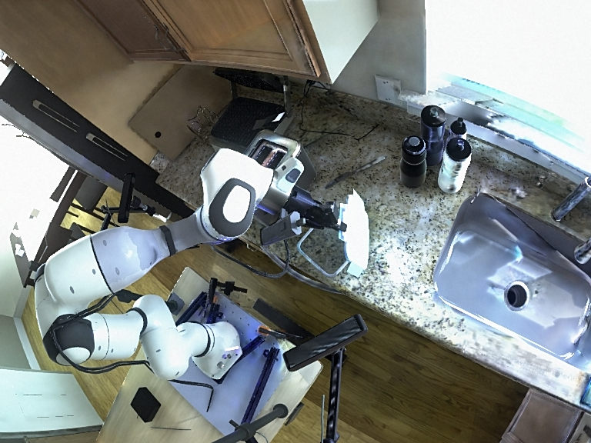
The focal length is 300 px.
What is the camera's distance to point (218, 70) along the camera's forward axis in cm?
102.3

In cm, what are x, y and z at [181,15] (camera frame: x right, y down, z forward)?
(-27.1, -48.8, 55.9)

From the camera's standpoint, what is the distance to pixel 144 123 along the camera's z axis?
1140mm

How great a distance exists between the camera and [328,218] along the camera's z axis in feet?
2.328

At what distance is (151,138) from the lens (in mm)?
1206

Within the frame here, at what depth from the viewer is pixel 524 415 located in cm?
100.0

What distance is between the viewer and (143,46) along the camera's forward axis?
0.798m

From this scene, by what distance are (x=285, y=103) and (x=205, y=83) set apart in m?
0.439

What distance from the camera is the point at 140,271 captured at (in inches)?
17.98

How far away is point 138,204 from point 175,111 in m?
0.535

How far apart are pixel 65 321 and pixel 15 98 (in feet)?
2.935

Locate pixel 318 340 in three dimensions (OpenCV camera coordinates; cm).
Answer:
(4.4, 22.4, 53.5)

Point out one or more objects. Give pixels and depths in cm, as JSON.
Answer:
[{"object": "black cycling squeeze bottle", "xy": [410, 177], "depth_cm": 86.6}, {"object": "table knife", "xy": [348, 174], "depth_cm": 102.6}, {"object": "white bottle", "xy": [453, 184], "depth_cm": 82.8}]

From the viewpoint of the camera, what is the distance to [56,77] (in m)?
0.750

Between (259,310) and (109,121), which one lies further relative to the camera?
(259,310)

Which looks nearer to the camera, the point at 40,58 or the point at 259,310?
the point at 40,58

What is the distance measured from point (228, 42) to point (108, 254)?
52.0 cm

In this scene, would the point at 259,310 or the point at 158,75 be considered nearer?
the point at 158,75
